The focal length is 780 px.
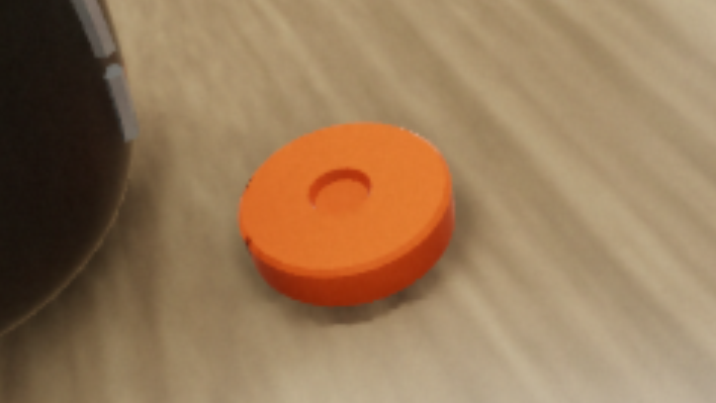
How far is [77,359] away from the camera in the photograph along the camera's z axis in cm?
12.8

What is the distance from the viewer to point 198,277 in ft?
0.450

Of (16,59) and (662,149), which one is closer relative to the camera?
(16,59)

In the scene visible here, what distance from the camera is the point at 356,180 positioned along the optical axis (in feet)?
0.449

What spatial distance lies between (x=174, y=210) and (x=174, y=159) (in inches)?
0.63

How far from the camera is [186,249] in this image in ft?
0.468

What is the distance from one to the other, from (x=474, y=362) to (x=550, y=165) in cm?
4.1

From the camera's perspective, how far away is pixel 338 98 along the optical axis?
0.166m

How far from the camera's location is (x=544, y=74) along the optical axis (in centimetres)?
15.9

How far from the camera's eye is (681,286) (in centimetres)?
12.0

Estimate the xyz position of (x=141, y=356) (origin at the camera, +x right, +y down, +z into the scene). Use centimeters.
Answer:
(-3.7, 2.6, 12.6)

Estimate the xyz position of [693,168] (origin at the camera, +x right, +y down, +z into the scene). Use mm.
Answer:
(51, -5, 135)

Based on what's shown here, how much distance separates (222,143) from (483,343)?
0.072m

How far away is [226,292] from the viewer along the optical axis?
0.438ft

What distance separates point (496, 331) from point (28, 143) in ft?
0.241
